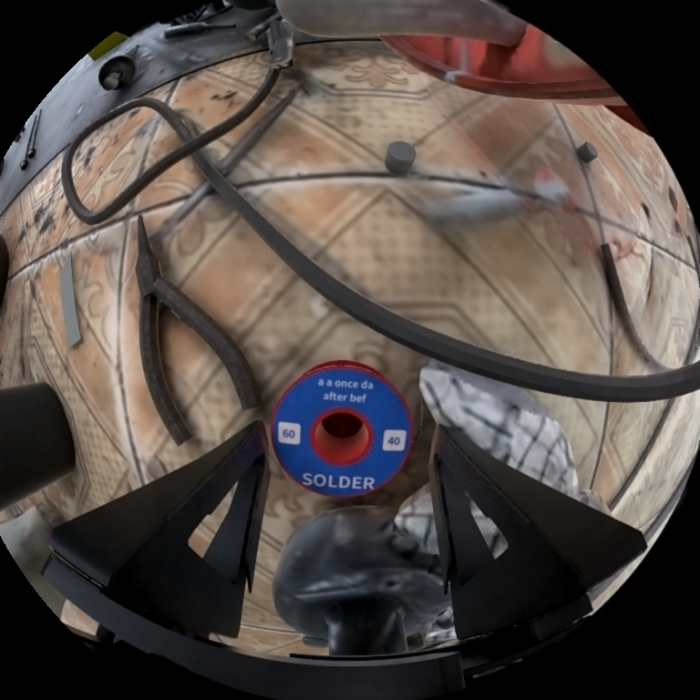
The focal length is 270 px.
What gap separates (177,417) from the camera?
0.361 feet

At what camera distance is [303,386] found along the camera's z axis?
0.093 m

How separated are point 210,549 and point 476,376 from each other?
0.365 ft

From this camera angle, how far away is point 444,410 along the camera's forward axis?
92 mm

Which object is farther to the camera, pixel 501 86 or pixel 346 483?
pixel 346 483

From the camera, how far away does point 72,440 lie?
0.115 m

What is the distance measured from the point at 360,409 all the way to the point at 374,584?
0.078 meters

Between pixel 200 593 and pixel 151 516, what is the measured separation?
0.027 metres

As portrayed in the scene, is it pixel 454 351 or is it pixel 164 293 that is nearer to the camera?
pixel 454 351

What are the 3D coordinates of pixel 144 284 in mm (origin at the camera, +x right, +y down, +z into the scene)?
(-96, -30, 100)

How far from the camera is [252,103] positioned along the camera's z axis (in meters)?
0.095

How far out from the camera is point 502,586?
0.126 feet

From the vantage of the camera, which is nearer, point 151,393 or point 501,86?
point 501,86

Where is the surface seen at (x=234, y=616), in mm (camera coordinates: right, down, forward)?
(-36, 84, 51)

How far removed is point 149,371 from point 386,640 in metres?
0.156

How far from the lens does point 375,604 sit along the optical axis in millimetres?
80

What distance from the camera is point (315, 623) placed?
0.085 meters
